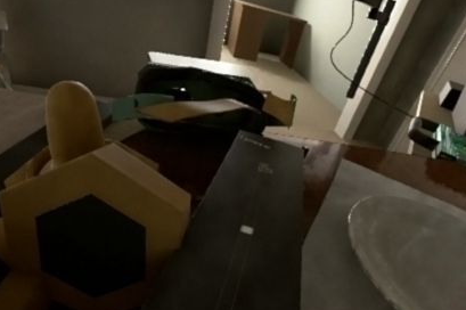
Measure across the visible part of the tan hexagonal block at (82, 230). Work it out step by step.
Real span ≈ 10.1 cm
Edge pixels: (45, 286), (132, 156)
Span in pixels = sqrt((132 - 45)^2 + (286 - 156)^2) = 156 px
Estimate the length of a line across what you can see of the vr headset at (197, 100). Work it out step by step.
Real span ≈ 17.5 cm
Edge pixels: (133, 94), (293, 111)
Span in pixels = sqrt((293 - 133)^2 + (111 - 94)^2) = 161 px
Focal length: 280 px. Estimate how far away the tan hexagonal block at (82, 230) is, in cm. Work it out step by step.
Distance from the camera = focal length * real span / span in pixels = 280 * 10.1 / 156 = 18.1 cm
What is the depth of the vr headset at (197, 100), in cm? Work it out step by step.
Distance from the camera = focal length * real span / span in pixels = 280 * 17.5 / 161 = 30.4 cm
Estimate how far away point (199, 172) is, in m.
0.364
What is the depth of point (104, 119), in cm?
38.7
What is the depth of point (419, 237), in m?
0.328
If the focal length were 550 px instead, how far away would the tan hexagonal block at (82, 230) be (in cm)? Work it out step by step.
Distance from the camera = focal length * real span / span in pixels = 550 * 10.1 / 156 = 35.6 cm
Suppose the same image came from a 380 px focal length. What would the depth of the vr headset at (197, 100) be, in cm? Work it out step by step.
Distance from the camera = focal length * real span / span in pixels = 380 * 17.5 / 161 = 41.3 cm
